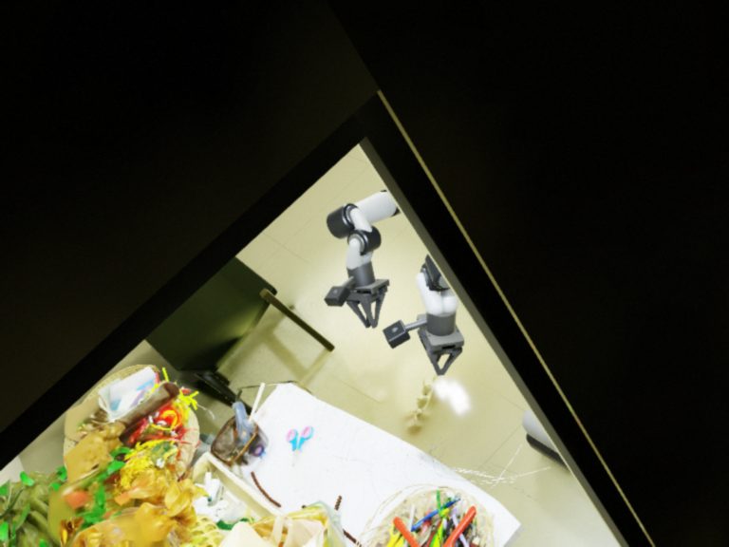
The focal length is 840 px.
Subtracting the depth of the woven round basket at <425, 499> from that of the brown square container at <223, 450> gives 0.43 metres.
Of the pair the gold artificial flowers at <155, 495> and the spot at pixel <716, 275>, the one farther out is the gold artificial flowers at <155, 495>.
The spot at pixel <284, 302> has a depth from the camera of 3.74 metres.
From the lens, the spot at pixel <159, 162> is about 0.66 metres away.
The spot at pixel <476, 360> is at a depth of 2.92 metres.
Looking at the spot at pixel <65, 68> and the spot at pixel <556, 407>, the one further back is the spot at pixel <556, 407>.
